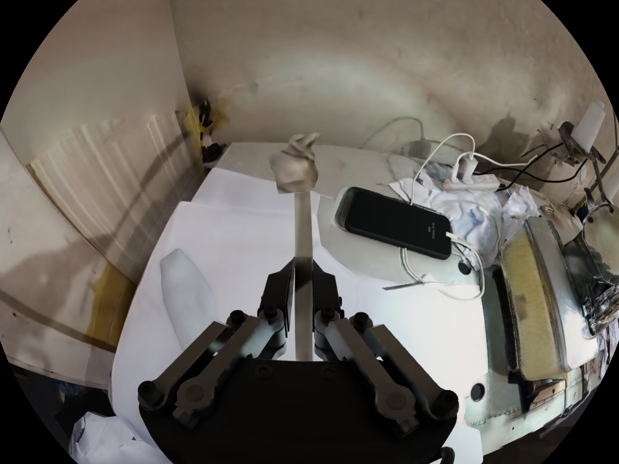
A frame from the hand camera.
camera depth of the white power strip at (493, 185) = 33 cm
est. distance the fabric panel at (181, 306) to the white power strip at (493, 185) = 55 cm
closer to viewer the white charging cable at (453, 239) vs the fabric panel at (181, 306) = the fabric panel
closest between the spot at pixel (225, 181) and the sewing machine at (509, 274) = the sewing machine at (509, 274)
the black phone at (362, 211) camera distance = 32 cm
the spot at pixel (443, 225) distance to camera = 31 cm
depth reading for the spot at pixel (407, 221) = 31 cm
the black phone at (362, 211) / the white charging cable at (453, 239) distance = 14 cm
